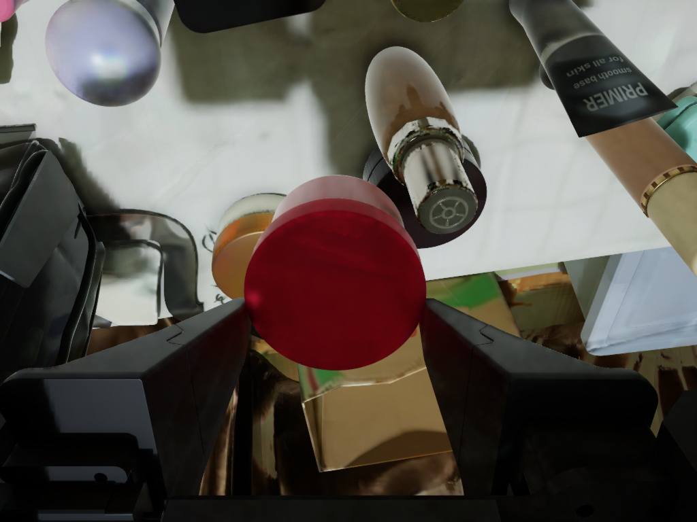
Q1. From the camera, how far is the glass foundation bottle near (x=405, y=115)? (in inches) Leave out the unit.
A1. 10.1

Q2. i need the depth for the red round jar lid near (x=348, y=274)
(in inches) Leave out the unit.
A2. 6.6

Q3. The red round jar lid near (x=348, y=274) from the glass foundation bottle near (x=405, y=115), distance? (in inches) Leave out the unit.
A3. 4.5

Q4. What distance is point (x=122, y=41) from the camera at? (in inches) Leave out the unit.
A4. 7.6

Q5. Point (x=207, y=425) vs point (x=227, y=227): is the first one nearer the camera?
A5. Yes.

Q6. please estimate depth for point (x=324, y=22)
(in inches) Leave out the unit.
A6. 11.9

